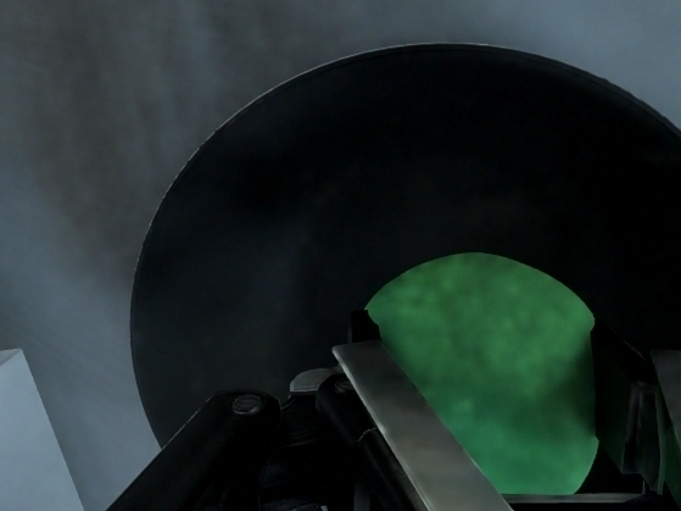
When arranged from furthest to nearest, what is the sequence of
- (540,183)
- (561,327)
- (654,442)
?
1. (540,183)
2. (561,327)
3. (654,442)

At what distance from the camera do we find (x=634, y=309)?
0.213m

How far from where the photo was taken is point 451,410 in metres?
0.141

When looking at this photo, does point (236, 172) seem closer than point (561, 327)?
No

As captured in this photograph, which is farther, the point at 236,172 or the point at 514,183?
the point at 514,183

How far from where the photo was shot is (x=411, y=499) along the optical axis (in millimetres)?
84

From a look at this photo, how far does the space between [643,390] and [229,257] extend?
5.28 inches

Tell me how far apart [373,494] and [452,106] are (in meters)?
0.134

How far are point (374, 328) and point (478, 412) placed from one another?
30 millimetres

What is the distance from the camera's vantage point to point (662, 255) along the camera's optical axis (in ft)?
0.647

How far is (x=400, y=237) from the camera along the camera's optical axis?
231 millimetres

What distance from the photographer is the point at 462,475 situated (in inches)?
3.31

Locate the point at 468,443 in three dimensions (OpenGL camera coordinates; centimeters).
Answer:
(2.7, -4.0, -14.2)

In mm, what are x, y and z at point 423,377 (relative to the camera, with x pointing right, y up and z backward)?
(18, -26, -143)

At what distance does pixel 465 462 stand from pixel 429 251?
0.485 feet

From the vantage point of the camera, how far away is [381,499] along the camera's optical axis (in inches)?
3.60

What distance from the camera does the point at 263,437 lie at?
0.370ft

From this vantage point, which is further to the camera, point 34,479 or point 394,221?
point 394,221

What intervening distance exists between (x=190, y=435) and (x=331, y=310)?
138 mm

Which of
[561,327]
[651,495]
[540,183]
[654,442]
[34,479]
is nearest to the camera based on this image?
[651,495]

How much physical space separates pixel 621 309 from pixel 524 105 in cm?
7.8

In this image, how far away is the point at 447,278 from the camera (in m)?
0.152

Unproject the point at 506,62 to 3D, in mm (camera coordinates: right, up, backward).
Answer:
(39, 45, -156)
